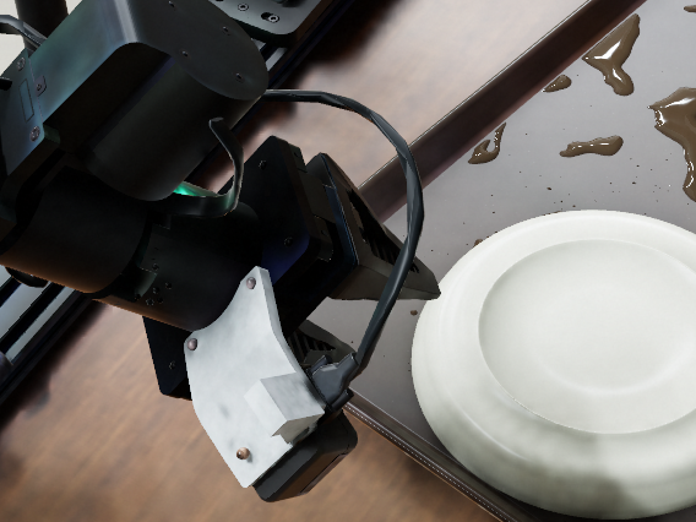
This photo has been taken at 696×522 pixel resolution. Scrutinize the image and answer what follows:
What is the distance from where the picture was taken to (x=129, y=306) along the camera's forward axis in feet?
2.79

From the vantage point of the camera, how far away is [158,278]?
83.9cm

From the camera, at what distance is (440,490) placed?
100.7cm

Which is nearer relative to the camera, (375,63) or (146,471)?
(146,471)

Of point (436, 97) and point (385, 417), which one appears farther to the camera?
point (436, 97)

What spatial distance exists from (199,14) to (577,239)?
33.4 cm

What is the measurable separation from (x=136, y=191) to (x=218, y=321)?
0.288 feet

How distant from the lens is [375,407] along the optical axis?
1.04 metres

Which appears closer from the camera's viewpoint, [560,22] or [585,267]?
[585,267]

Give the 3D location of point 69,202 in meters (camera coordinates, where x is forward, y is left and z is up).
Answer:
(0.806, 0.105, 0.022)

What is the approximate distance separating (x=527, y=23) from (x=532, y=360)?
266mm

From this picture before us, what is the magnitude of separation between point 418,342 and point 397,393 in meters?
0.03

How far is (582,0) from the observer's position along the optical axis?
123.1 cm

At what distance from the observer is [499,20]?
48.09 inches

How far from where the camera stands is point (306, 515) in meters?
1.00

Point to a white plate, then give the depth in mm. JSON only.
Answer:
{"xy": [574, 414], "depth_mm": 1003}

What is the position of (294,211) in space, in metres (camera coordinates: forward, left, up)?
(0.854, 0.021, 0.020)

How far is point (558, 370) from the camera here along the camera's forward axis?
1.02 metres
